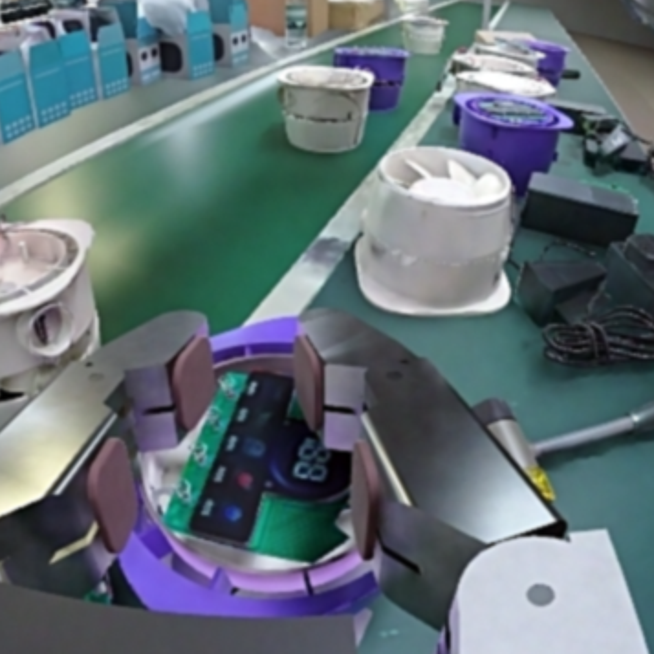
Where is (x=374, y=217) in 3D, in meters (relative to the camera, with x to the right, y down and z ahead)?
(0.040, -0.090, 0.403)

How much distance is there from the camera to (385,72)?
0.80 metres

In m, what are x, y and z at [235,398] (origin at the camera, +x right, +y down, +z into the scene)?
(-0.039, 0.032, 0.215)

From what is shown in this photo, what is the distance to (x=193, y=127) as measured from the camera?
2.531ft

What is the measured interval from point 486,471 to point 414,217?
29.0 cm

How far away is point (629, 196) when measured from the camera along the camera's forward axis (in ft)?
1.59

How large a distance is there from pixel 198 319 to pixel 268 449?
57 millimetres

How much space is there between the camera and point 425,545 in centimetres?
9.6

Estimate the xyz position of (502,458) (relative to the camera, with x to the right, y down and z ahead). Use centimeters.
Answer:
(4.0, 3.1, 10.7)

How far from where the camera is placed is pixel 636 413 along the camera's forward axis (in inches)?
11.68

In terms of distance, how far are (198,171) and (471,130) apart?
1.188 ft

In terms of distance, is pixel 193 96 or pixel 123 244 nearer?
pixel 123 244

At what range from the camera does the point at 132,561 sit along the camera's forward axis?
0.15 meters

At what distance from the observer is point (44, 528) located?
92mm

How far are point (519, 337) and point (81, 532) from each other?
35.9cm

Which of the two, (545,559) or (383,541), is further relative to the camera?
(383,541)

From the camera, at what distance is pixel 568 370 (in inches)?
14.17

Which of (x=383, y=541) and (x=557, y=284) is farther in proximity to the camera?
(x=557, y=284)

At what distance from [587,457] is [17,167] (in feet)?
2.56

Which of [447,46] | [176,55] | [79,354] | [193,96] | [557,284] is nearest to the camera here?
[79,354]

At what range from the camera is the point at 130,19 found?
0.87 meters

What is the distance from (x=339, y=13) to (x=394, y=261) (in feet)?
5.49

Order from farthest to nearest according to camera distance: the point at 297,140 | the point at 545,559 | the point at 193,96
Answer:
the point at 193,96
the point at 297,140
the point at 545,559
